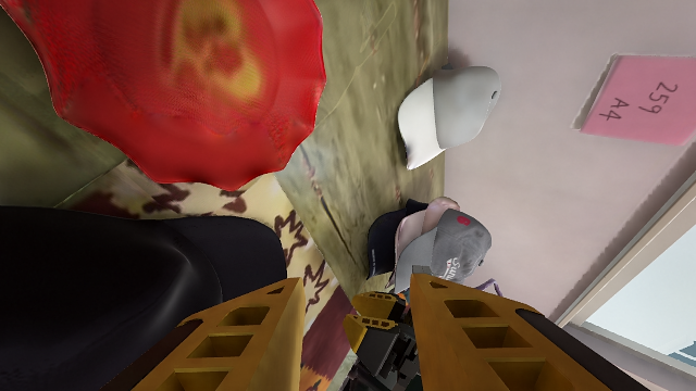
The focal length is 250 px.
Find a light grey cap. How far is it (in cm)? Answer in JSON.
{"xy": [438, 111], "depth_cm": 46.8}
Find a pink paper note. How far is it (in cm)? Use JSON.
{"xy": [657, 92], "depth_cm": 41.7}
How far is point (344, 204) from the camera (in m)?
0.409
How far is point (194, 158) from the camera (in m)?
0.195
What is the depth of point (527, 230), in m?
0.771
